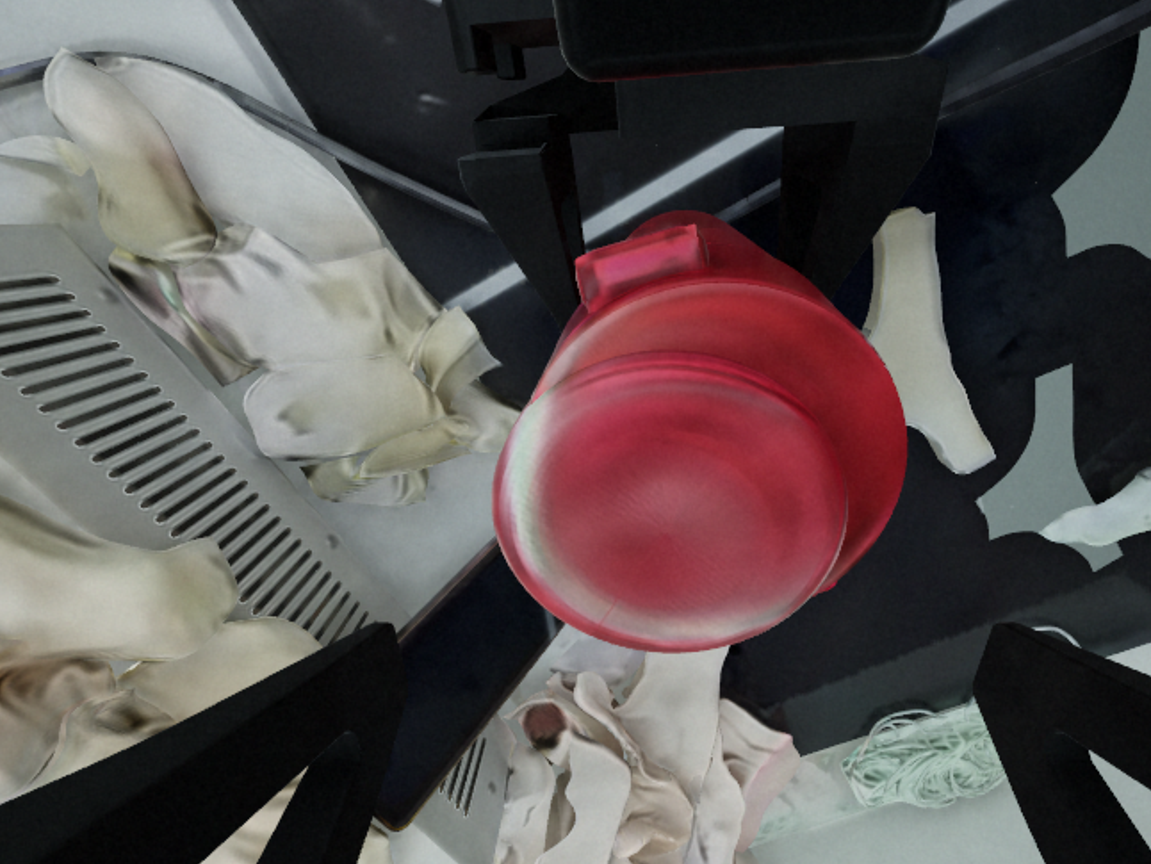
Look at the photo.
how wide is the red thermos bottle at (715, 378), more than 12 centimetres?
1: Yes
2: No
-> 2: No
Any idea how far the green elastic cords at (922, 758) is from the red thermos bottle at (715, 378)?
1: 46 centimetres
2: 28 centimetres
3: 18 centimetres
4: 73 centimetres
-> 1: 46 centimetres
